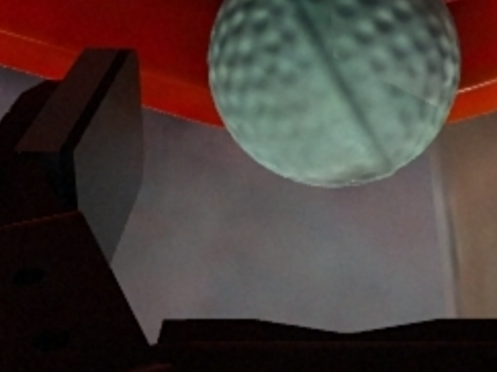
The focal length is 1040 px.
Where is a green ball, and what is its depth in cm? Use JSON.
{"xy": [336, 60], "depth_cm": 14.8}
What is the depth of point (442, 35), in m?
0.16
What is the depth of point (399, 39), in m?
0.15
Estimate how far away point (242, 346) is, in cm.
8.3
